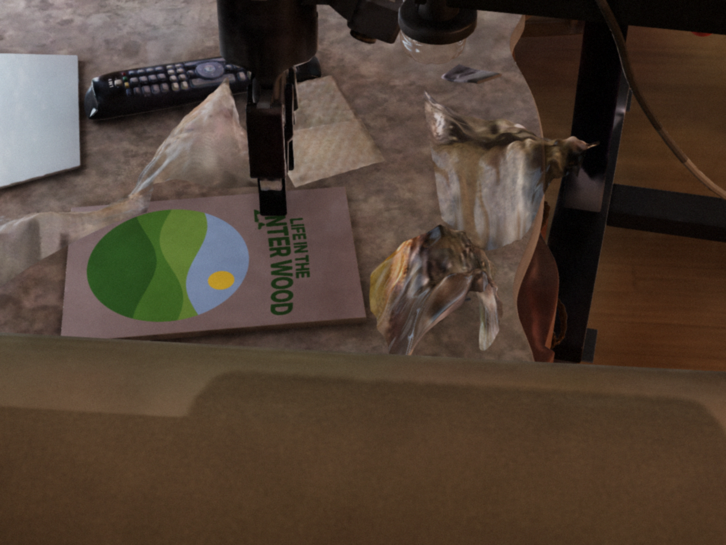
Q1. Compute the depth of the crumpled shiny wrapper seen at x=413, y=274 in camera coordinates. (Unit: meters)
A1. 0.907 m

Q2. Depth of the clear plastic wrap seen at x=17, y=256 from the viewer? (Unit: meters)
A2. 0.952 m

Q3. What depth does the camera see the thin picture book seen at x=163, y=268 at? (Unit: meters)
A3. 0.955 m

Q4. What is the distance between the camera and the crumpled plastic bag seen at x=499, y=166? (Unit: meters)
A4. 0.997 m

